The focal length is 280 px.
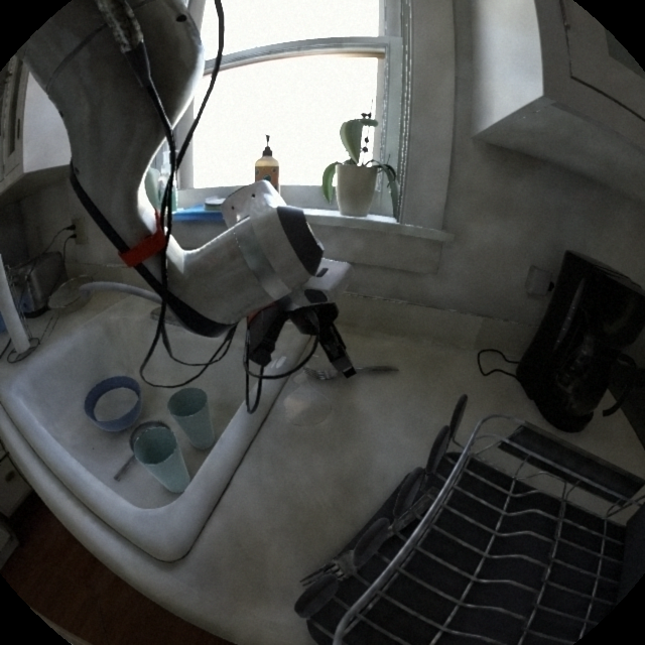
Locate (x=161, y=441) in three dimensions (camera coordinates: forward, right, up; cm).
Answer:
(45.2, -31.2, -23.2)

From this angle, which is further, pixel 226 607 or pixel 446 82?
pixel 446 82

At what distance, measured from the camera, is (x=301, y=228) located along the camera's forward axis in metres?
0.26

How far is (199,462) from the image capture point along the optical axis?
1.697 feet

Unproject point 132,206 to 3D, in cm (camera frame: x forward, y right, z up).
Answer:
(16.8, -14.5, 8.9)

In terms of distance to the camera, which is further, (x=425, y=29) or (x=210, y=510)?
(x=425, y=29)

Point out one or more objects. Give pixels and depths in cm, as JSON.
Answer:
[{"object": "dish rack", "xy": [483, 534], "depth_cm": 22.6}, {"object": "black coffee maker", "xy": [587, 288], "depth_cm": 32.9}, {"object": "teal cup", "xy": [157, 460], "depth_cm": 44.8}, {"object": "window sash", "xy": [386, 42], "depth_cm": 40.2}]

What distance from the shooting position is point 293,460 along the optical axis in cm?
35.5

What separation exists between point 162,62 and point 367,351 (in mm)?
579

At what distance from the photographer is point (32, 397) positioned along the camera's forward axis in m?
0.40

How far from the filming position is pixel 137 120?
0.11 meters

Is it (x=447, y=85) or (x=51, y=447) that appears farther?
(x=447, y=85)

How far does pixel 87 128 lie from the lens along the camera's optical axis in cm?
9.7

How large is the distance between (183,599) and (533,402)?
0.66m

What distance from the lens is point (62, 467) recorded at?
0.805 feet

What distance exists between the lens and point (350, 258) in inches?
23.41

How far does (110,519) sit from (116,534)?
0.82 inches

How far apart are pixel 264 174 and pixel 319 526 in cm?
63.8
